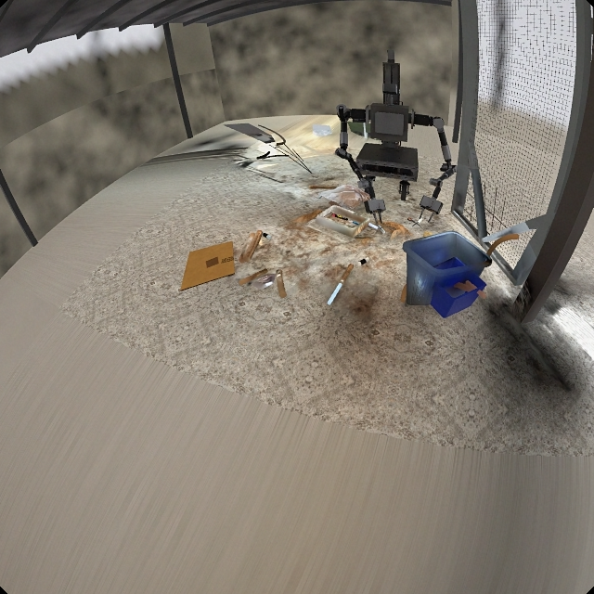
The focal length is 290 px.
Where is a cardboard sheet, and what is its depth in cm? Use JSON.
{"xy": [209, 259], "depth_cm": 190.5}
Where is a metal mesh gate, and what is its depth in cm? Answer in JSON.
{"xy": [471, 51], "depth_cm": 101.9}
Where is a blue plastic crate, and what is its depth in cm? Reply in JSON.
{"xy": [444, 309], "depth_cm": 132.4}
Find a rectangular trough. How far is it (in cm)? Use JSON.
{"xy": [320, 219], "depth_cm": 204.2}
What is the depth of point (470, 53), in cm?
103.1
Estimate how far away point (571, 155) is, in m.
0.692
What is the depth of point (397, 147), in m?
2.154
